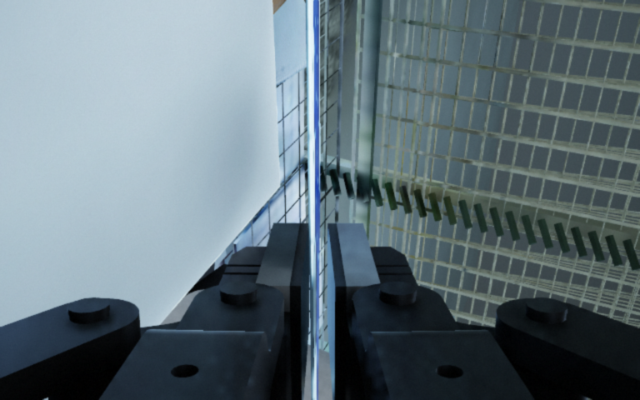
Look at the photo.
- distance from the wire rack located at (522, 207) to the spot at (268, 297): 116.6 cm
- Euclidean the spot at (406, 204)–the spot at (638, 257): 38.7 cm
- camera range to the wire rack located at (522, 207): 120.7 cm
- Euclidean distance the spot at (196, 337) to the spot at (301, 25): 95.8 cm
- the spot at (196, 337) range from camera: 7.1 cm
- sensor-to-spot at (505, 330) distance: 8.7 cm
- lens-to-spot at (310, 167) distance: 9.7 cm
